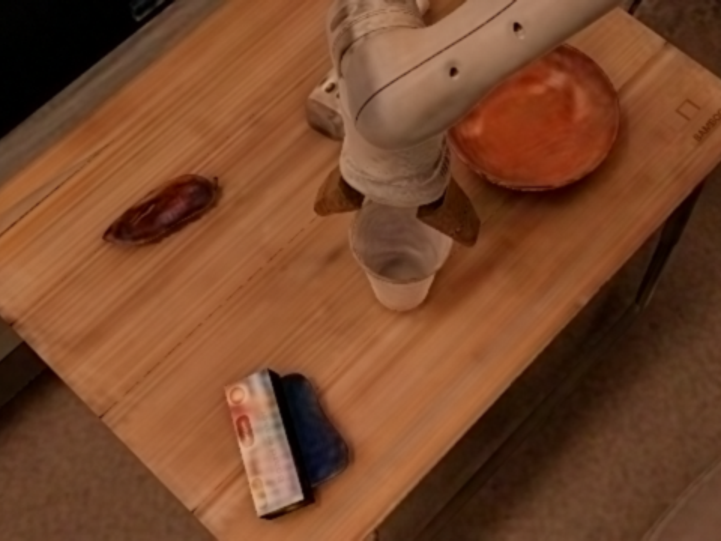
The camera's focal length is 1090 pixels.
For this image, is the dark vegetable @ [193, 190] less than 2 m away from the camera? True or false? true
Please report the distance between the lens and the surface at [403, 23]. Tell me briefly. The surface at [403, 23] sits about 0.80 m away.
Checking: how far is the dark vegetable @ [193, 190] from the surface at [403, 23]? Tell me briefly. It comes to 0.50 m.
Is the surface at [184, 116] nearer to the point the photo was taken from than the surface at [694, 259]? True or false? true
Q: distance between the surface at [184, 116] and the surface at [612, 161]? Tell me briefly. Just about 0.52 m.
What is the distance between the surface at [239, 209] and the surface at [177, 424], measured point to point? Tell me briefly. Best guess: 0.26 m.
